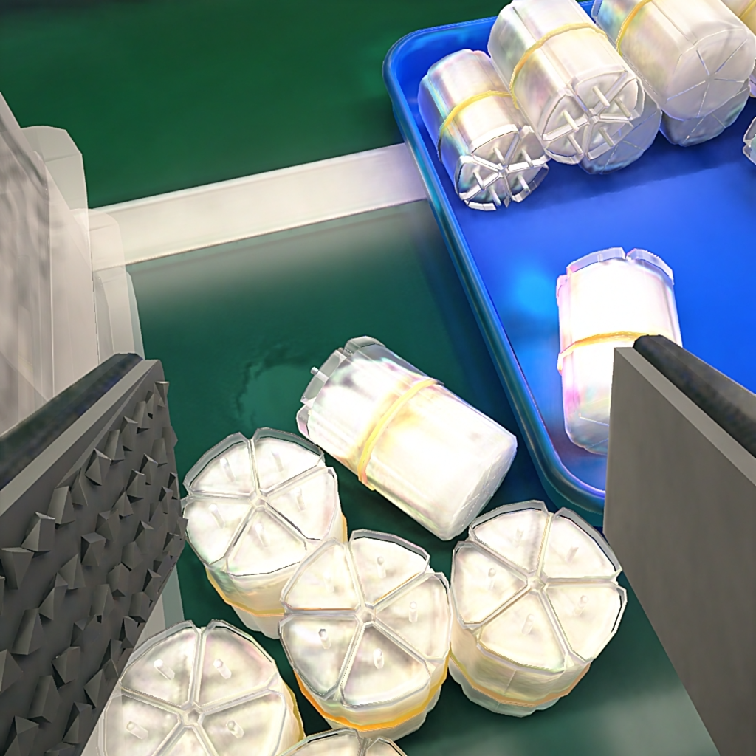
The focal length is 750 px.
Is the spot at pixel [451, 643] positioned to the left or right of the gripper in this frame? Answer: Right.
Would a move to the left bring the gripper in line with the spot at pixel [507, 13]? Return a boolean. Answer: False
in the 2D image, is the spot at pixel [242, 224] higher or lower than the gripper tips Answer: Higher.
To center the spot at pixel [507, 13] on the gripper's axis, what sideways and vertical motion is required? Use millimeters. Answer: 45 millimeters to the right and 79 millimeters up.
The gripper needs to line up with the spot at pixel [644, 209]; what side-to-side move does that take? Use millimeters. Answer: 107 millimeters to the right.
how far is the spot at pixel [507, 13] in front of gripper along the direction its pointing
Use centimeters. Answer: Roughly 23.6 centimeters.
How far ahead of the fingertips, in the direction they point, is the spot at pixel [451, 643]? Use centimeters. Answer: Roughly 8.0 centimeters.
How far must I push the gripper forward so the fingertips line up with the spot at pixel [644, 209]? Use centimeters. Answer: Roughly 23.9 centimeters.
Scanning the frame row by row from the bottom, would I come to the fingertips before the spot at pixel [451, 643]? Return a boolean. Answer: False.
